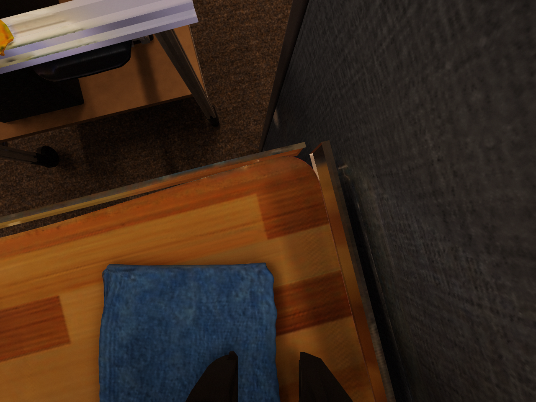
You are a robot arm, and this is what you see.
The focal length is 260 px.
Alignment to the spot at (140, 236), two components please: lateral and vertical. Roughly is fine.
Answer:
Left by 8 centimeters; up by 7 centimeters
In the wrist cam, what up/down offset separates the end effector's pointing axis from the spot at (278, 210)? Roughly is fine.
Answer:
Up by 9 centimeters
Robot, how far forward along the gripper's pointing direction is the spot at (278, 210) from your fingertips? Roughly is fine.
Answer:
3 centimeters
What is the two-direction offset between the gripper axis and the spot at (192, 81)? Roughly is fine.
Answer:
Left by 13 centimeters; up by 30 centimeters
